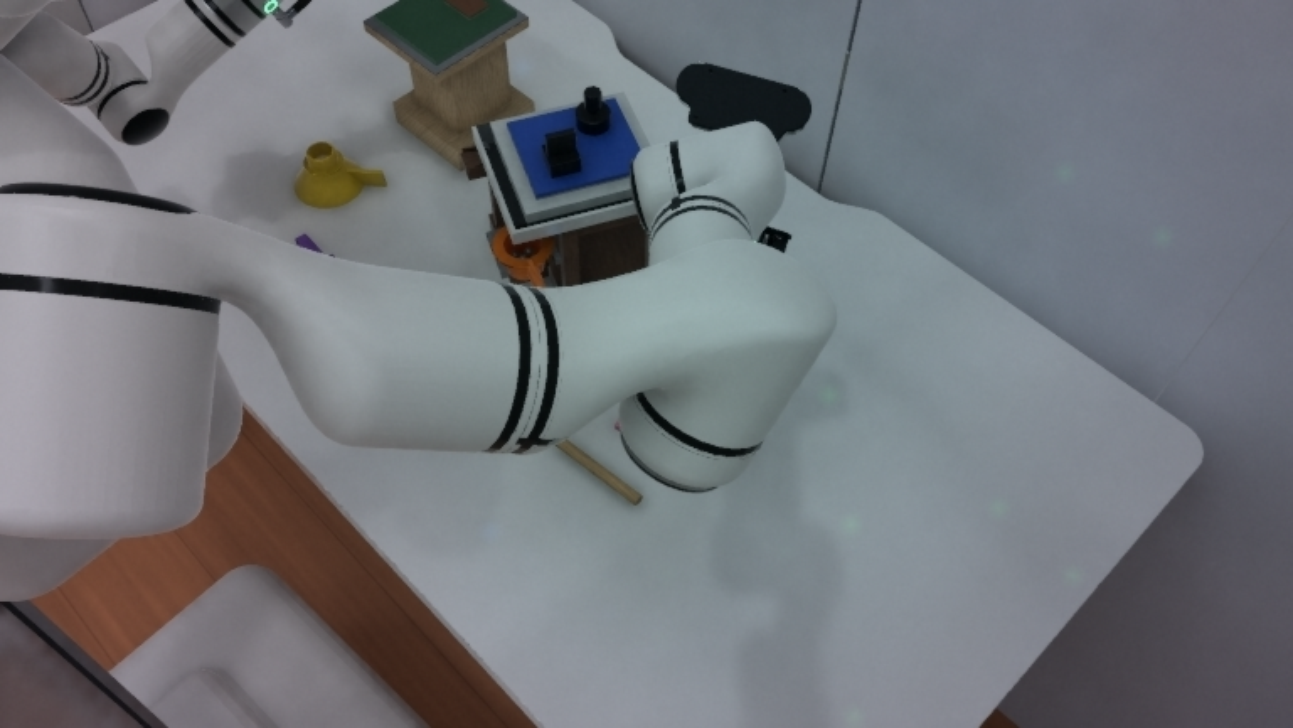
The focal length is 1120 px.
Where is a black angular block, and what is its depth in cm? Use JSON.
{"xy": [554, 159], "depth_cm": 96.9}
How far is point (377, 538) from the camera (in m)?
0.941
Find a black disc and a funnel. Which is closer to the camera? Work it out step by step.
Black disc: at (593, 118), depth ≈ 99.8 cm
Funnel: at (335, 186), depth ≈ 114.5 cm
Compare the depths: 99.8 < 114.5
Closer to the camera: black disc
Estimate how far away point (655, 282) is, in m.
0.467
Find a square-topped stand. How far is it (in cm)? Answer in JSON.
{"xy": [490, 98], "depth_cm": 117.6}
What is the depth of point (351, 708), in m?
1.288
